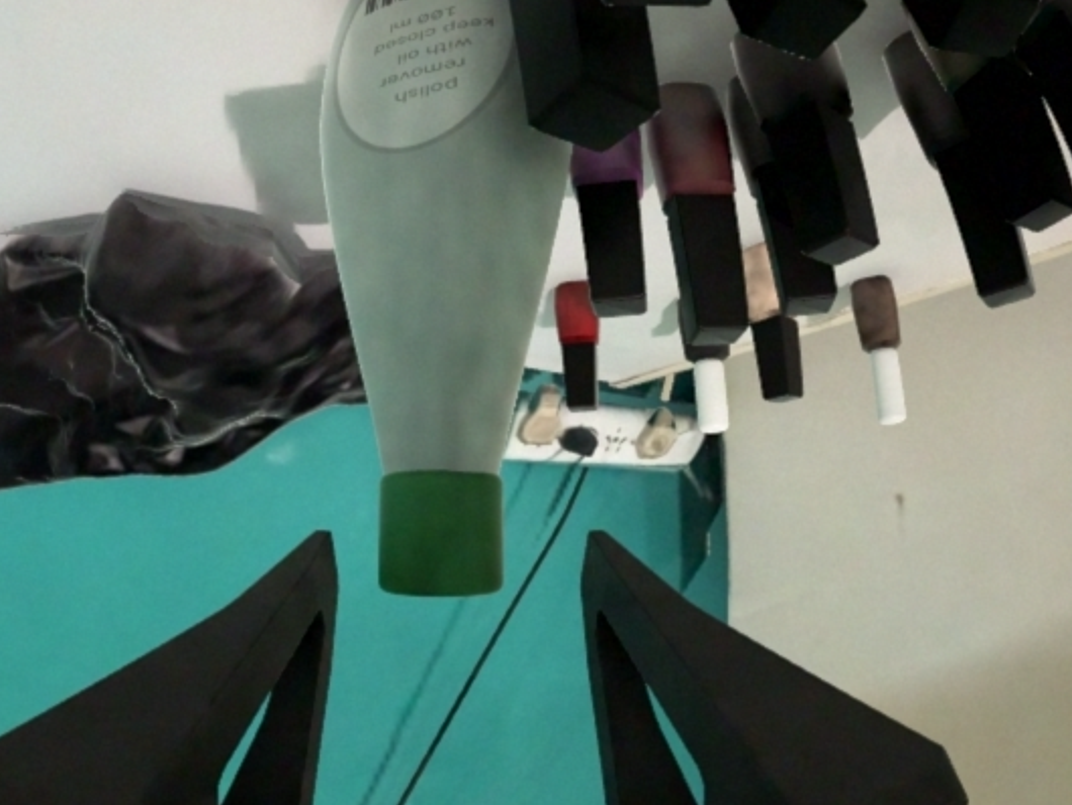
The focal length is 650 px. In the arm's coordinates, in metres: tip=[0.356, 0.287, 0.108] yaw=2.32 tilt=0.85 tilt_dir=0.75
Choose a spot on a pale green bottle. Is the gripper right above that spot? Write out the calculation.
Pale green bottle: pixel (417, 166)
Spot straight below the gripper: (459, 485)
Gap right in the picture ≈ -0.008 m
Gap up in the picture ≈ 0.013 m
Picture right, in the arm's axes = (cos(yaw), sin(yaw)) = (cos(2.32), sin(2.32)) = (-0.681, 0.732)
Picture up, in the arm's axes = (-sin(yaw), cos(yaw)) = (-0.732, -0.681)
Move = gap right × picture right + gap up × picture up = -0.008 × (-0.681, 0.732) + 0.013 × (-0.732, -0.681) = (-0.004, -0.015) m
Target = tip + move = (0.356, 0.287) + (-0.004, -0.015) = (0.352, 0.272) m
Distance to move = √((-0.004)² + (-0.015)²) = 0.016 m
Lined up (within 0.02 m)? 0.016 < 0.02, so yes
